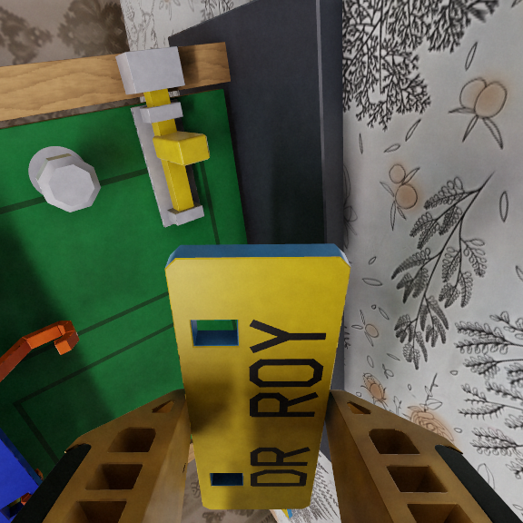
To bring the tool in line with the hook at pixel (53, 333), nudge it left.
The fingertips would draw level with the hook at pixel (53, 333) after a forward move of 42 mm.
